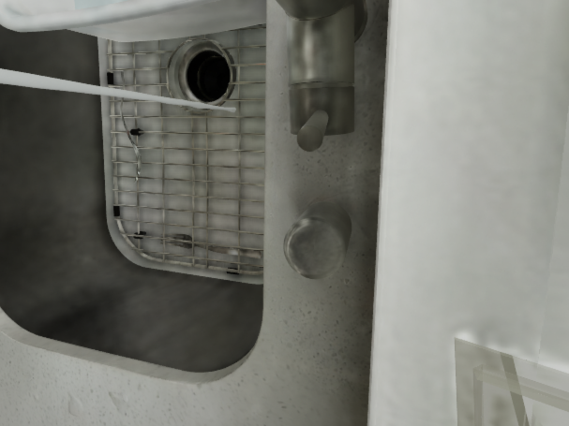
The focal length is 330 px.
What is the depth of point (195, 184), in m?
0.581
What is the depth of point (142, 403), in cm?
35.5
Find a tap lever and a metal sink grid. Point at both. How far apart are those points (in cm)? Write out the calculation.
Tap lever: at (335, 103), depth ≈ 19.3 cm
Metal sink grid: at (140, 234), depth ≈ 59.5 cm
Difference in the image plane ≈ 34.5 cm
Depth difference = 59.5 - 19.3 = 40.2 cm
Straight-line distance = sqrt(difference in the image plane^2 + depth difference^2) = sqrt(34.5^2 + 40.2^2) = 53.0 cm
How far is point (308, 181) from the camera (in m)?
0.277
